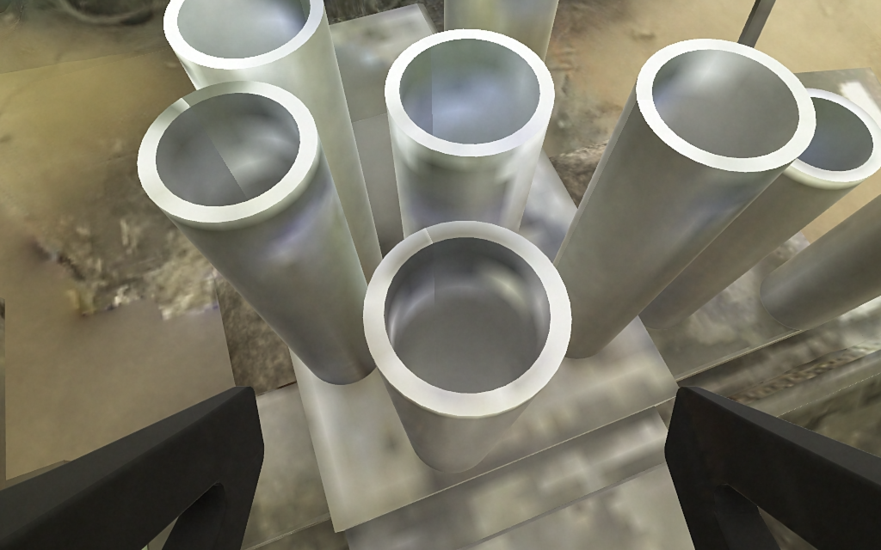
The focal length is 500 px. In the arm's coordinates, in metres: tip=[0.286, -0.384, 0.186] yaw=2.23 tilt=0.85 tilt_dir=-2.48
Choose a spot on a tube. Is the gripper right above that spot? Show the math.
Tube: pixel (478, 314)
Going straight down, the gripper lands at: (448, 479)
Gap right in the picture: about 0.008 m
Gap up in the picture: about 0.041 m
Picture right, in the arm's axes = (cos(yaw), sin(yaw)) = (cos(2.23), sin(2.23)) = (-0.612, 0.790)
Picture up, in the arm's axes = (-sin(yaw), cos(yaw)) = (-0.790, -0.612)
Move = gap right * picture right + gap up * picture up = 0.008 * (-0.612, 0.790) + 0.041 * (-0.790, -0.612) = (-0.037, -0.019) m
Goal = tip + move = (0.286, -0.384) + (-0.037, -0.019) = (0.249, -0.403) m
Distance to move = sqrt((-0.037)^2 + (-0.019)^2) = 0.042 m
Lined up (within 0.02 m)? 0.042 >= 0.02, so no
